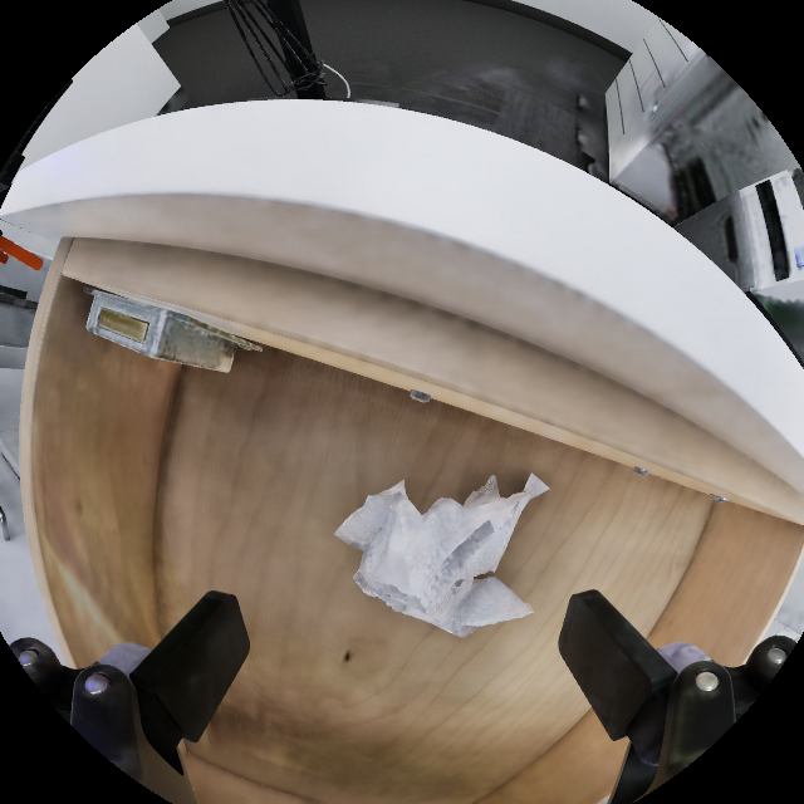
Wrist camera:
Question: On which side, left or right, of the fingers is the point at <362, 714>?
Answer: left

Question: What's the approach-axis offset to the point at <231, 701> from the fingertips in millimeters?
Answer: 57

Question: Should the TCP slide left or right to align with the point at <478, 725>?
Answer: right

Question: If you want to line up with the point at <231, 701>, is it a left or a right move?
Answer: left

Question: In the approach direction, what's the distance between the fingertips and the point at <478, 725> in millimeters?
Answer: 57

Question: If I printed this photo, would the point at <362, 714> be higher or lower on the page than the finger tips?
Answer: Lower.

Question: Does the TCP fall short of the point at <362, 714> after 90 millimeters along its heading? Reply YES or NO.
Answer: NO.

